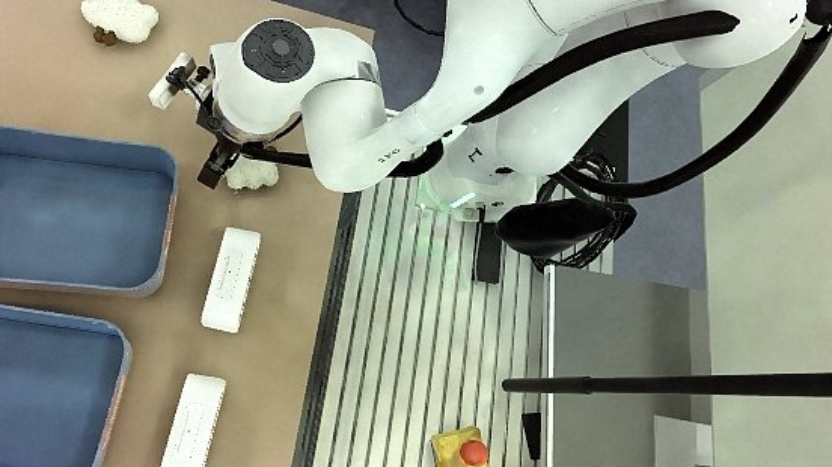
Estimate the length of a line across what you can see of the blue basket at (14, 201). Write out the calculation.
Real size ~ 20.4 cm
Opposite edges: (34, 289), (55, 132)
Size in pixels = sqrt((55 - 34)**2 + (289 - 132)**2) = 158 px
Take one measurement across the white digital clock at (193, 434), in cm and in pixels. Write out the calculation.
Real size ~ 4.8 cm
Opposite edges: (172, 428), (210, 440)
Size in pixels = sqrt((210 - 172)**2 + (440 - 428)**2) = 40 px
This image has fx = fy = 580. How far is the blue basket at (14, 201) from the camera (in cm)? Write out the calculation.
Distance = focal length * real size / size in pixels = 580 * 20.4 / 158 = 74.9 cm
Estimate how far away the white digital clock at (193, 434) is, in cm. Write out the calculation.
Distance = focal length * real size / size in pixels = 580 * 4.8 / 40 = 69.6 cm
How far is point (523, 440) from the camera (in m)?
1.017
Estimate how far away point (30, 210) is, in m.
0.789
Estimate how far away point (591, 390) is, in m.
0.768
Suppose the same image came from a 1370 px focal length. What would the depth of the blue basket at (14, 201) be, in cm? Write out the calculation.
Distance = focal length * real size / size in pixels = 1370 * 20.4 / 158 = 176.9 cm
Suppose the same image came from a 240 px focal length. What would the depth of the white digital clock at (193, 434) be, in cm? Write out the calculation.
Distance = focal length * real size / size in pixels = 240 * 4.8 / 40 = 28.8 cm
